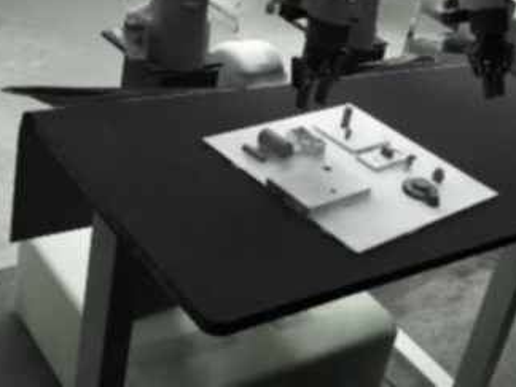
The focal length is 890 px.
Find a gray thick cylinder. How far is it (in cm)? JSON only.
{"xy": [279, 144], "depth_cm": 154.1}
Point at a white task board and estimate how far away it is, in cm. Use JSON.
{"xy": [332, 191], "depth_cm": 147.3}
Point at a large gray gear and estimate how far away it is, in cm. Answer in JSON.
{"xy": [426, 191], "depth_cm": 154.3}
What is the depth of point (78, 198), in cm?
171.8
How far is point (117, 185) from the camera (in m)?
1.372
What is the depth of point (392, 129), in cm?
176.5
